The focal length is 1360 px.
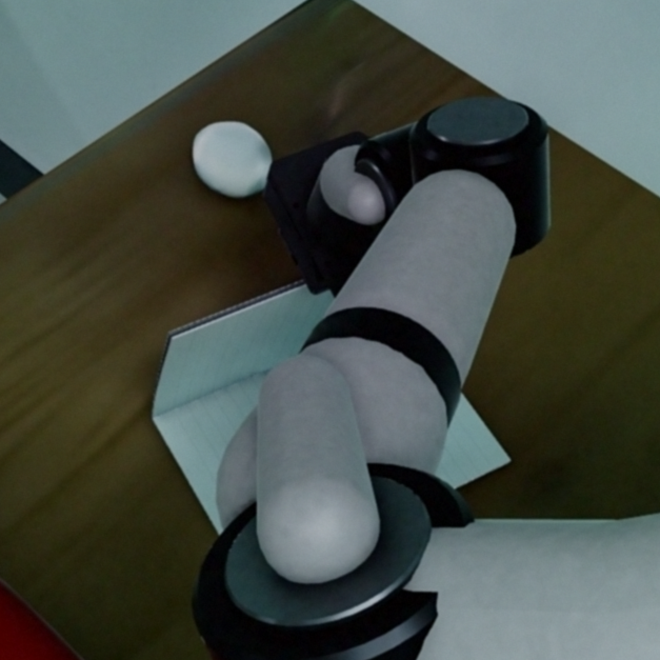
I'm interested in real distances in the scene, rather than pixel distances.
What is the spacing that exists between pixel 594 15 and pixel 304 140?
25.7 centimetres

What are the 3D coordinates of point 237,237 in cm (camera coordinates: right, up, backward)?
(-7.3, 7.3, -108.3)

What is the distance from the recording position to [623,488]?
96.8cm

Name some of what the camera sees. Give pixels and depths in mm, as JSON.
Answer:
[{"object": "small white ball", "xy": [234, 167], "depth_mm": 1080}]

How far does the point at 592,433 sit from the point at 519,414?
54 mm

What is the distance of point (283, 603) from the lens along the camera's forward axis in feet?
1.262

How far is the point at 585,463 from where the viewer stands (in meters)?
0.979

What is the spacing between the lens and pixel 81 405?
978 mm

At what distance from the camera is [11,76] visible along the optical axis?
183.1 cm

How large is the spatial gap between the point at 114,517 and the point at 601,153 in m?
0.524

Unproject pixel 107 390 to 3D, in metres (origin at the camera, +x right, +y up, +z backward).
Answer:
(-0.161, -0.043, -0.987)

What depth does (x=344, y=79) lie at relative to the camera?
47.26 inches

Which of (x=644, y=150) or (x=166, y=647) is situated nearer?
(x=166, y=647)

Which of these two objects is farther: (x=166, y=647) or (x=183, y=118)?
(x=183, y=118)

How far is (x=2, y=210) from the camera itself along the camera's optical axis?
1082 millimetres

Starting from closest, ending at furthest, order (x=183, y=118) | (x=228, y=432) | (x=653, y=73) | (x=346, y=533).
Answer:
(x=346, y=533), (x=228, y=432), (x=653, y=73), (x=183, y=118)

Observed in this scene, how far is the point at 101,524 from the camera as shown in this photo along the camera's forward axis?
3.024 ft

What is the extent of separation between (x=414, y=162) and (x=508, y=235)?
0.063 meters
